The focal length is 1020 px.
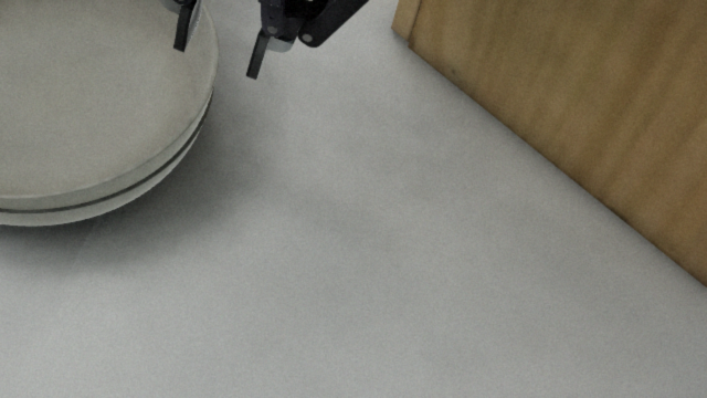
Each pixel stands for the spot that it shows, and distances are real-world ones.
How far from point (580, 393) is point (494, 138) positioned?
7.49 inches

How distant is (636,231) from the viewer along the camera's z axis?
686mm

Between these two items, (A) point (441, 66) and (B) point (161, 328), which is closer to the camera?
(B) point (161, 328)

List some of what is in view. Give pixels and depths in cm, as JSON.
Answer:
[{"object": "beige plate", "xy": [14, 219], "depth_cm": 57.5}]

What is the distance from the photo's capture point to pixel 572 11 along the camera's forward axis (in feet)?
2.03

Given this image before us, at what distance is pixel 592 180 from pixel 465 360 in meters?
0.16

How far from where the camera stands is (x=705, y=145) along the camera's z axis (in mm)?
605

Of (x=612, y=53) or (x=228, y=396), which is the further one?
(x=612, y=53)

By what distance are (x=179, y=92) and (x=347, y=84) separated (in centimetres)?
12.4

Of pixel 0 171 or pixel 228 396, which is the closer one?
pixel 228 396

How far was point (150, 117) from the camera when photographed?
64.4cm

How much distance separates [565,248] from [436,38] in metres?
0.17

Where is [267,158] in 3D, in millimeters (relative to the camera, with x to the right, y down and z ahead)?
(-56, -26, 670)

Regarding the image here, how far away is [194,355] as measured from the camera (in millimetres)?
585

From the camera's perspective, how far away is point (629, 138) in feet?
2.11

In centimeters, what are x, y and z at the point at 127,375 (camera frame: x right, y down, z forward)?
(-12.6, 9.8, 57.1)

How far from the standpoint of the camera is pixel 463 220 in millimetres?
668

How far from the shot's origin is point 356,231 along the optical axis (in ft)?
2.13
